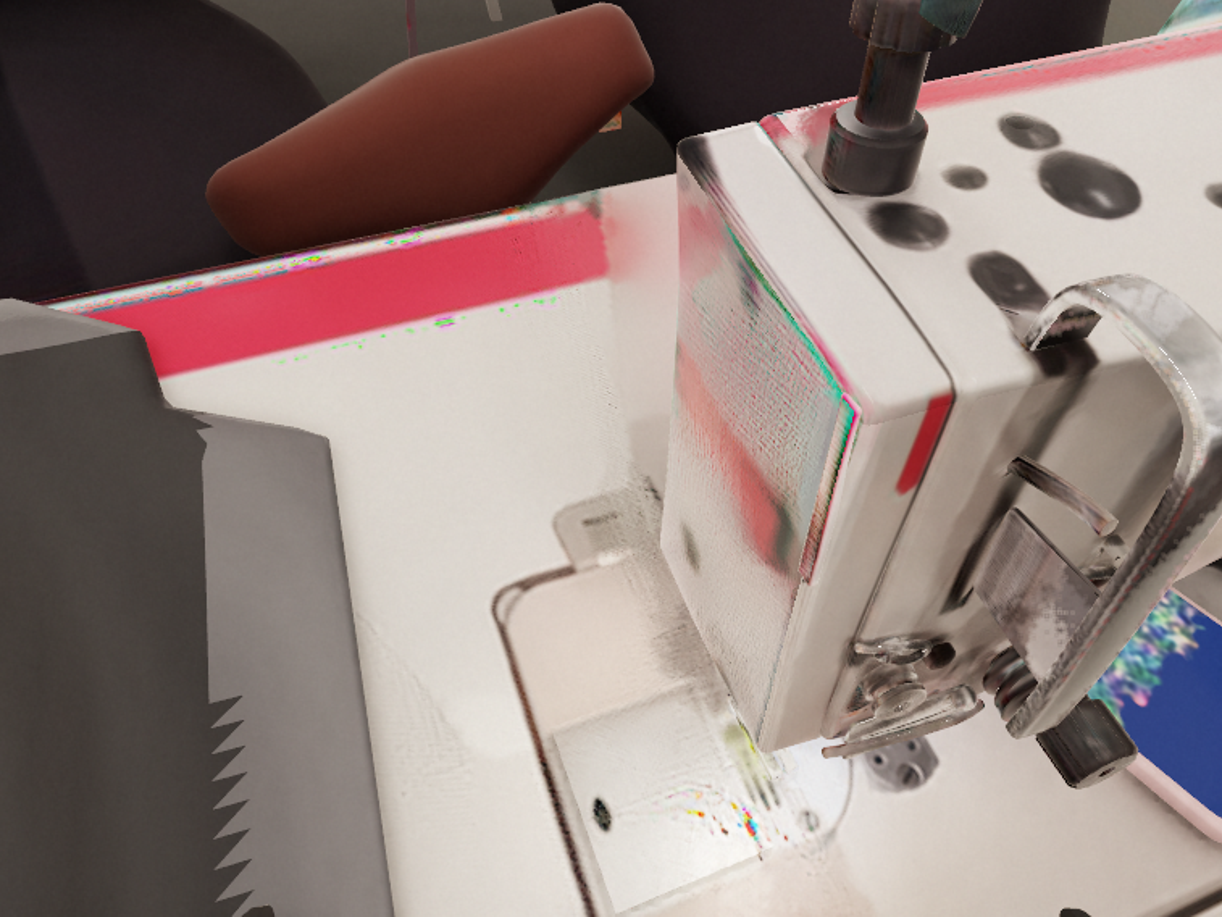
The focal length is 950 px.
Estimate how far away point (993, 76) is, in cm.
18.8
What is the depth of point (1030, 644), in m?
0.171
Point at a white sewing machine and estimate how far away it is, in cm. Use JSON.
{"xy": [870, 499], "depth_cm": 15.2}
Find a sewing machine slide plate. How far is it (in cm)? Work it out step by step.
Location: (678, 766)
Edge pixels: (623, 700), (695, 881)
Apparent size = √((695 − 623)² + (881 − 700)²) = 195 px
Actual size ≈ 6.3 cm
Distance = focal length × actual size ÷ apparent size = 950 × 6.3 ÷ 195 = 30.7 cm
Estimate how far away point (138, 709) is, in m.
0.322
